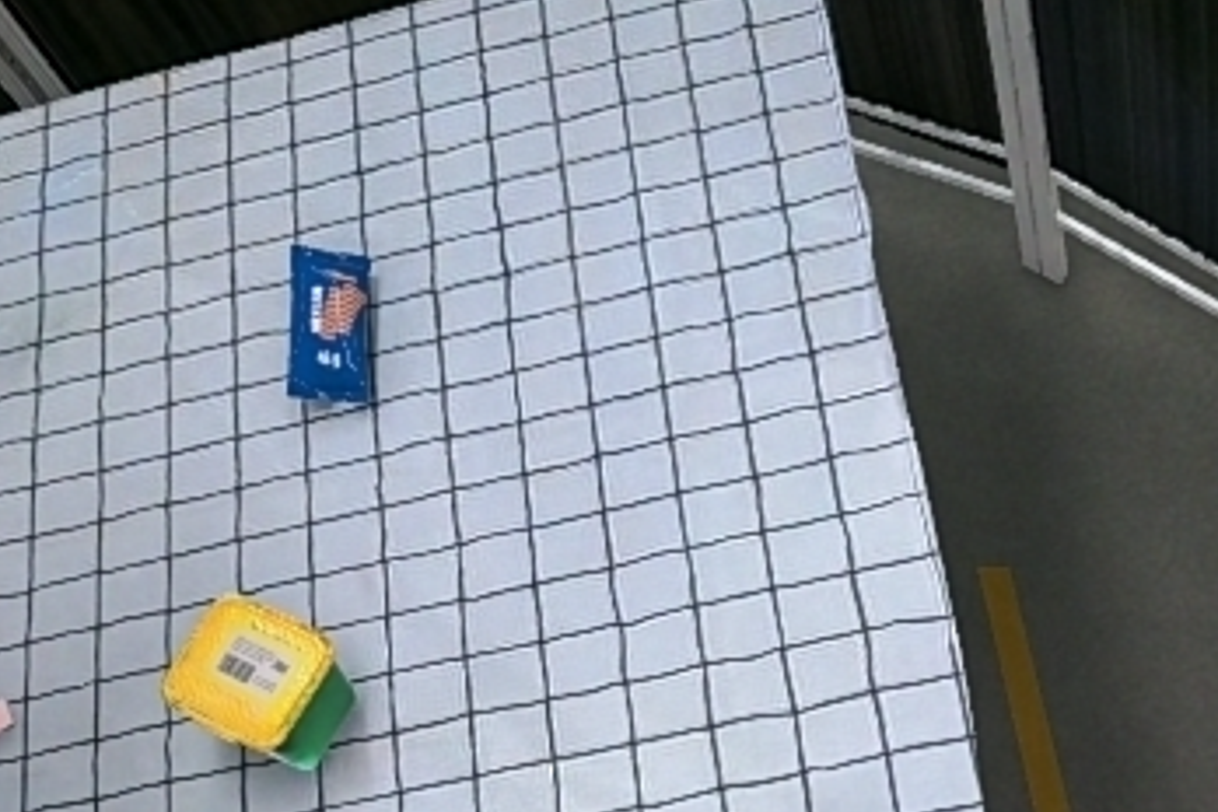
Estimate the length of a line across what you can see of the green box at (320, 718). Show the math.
Real size ~ 5.7 cm
Edges: (290, 762), (348, 679)
Apparent size = sqrt((348 - 290)**2 + (762 - 679)**2) = 101 px
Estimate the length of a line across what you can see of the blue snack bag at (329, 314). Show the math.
Real size ~ 10.0 cm
Edges: (329, 252), (329, 399)
Apparent size = 399 - 252 = 147 px
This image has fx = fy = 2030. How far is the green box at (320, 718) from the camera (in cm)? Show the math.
Depth = focal length * real size / apparent size = 2030 * 5.7 / 101 = 114.6 cm
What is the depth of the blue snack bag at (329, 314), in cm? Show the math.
Depth = focal length * real size / apparent size = 2030 * 10.0 / 147 = 138.1 cm
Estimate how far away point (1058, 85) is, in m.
1.790
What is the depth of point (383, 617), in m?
1.228
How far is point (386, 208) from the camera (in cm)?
137.7
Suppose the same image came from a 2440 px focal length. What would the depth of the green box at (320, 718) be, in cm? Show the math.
Depth = focal length * real size / apparent size = 2440 * 5.7 / 101 = 137.7 cm
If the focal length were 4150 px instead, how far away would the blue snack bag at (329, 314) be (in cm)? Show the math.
Depth = focal length * real size / apparent size = 4150 * 10.0 / 147 = 282.3 cm
